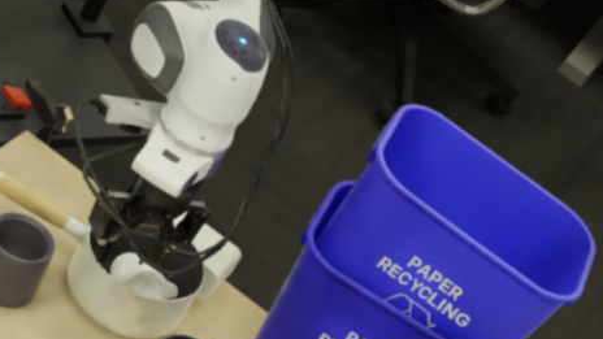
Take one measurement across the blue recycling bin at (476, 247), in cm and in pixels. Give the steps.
Physical size ≈ 27.8 cm
Edges: (361, 174), (568, 306)
Apparent size = sqrt((568 - 361)^2 + (306 - 174)^2) = 246 px
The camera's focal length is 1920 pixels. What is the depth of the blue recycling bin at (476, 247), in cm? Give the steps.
Distance = focal length * physical size / apparent size = 1920 * 27.8 / 246 = 217.0 cm
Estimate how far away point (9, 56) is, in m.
2.813
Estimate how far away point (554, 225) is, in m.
2.331
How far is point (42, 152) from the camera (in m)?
2.647
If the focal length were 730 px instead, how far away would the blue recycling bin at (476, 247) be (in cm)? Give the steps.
Distance = focal length * physical size / apparent size = 730 * 27.8 / 246 = 82.5 cm
